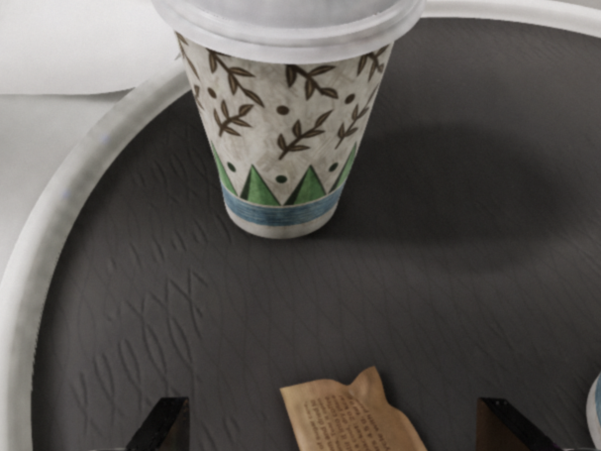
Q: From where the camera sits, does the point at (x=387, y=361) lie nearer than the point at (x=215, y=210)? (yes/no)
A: Yes.
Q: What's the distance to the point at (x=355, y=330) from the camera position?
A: I'd estimate 24.0 cm.
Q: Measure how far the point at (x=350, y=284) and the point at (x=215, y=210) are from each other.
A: Around 7.3 cm, point to point.
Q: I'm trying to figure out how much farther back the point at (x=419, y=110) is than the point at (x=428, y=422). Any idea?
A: Something like 11.2 cm.
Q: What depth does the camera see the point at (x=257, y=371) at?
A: It's 22.7 cm away.
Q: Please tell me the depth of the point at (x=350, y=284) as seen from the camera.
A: Estimated at 25.3 cm.
